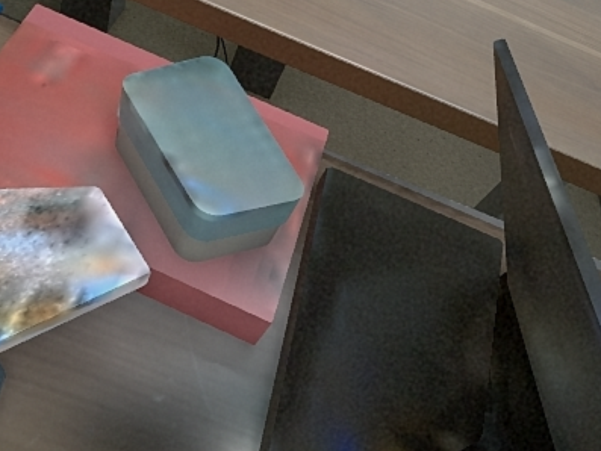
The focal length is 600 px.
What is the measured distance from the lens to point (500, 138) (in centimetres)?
36.7

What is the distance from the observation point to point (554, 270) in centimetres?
29.3

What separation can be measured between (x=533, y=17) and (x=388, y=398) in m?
0.426

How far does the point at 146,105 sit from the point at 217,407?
175mm

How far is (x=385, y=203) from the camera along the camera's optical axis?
45.1 centimetres

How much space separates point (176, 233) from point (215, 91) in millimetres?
92

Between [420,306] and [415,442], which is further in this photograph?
[420,306]

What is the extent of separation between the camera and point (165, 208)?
338mm

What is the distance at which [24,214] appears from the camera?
12.23 inches

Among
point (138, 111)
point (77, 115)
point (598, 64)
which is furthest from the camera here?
point (598, 64)

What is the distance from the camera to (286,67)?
1837mm

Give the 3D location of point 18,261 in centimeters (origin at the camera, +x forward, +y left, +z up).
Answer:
(29.4, 14.3, -1.8)

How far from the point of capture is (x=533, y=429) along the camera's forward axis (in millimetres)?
413

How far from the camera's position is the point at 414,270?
1.391 feet

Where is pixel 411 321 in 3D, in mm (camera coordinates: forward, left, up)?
(398, -69, -61)

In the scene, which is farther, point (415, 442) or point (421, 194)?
point (421, 194)

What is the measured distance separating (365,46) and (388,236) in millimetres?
154
